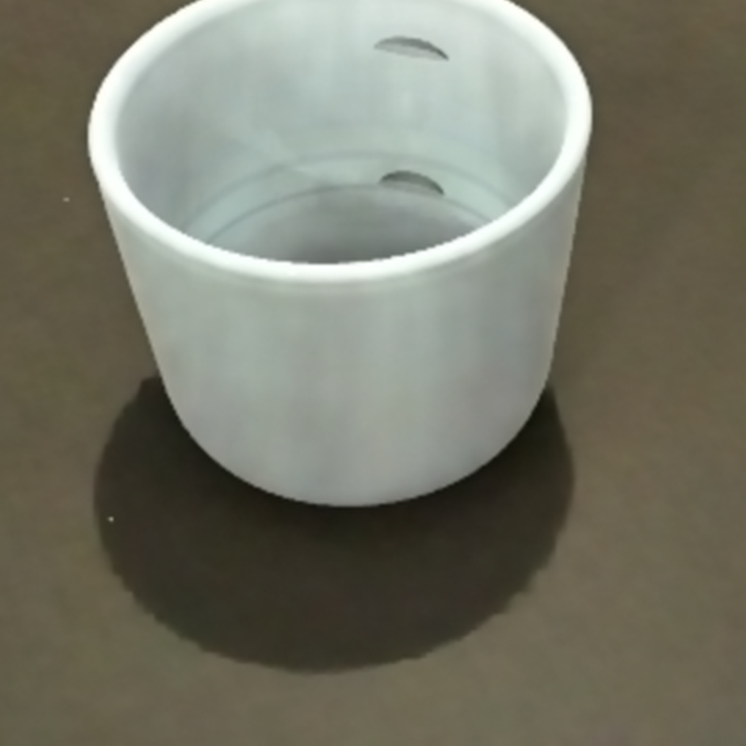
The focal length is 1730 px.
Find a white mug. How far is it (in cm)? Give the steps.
Location: (290, 287)
Opposite edges: (135, 302), (585, 158)
Span in the image = √((585 - 135)² + (302 - 158)²) = 472 px
Real span ≈ 8.3 cm
Distance from the camera = focal length · real span / span in the image = 1730 · 8.3 / 472 = 30.4 cm
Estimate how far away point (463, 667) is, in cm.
31.0
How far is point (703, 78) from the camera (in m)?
0.436
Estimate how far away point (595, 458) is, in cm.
34.5
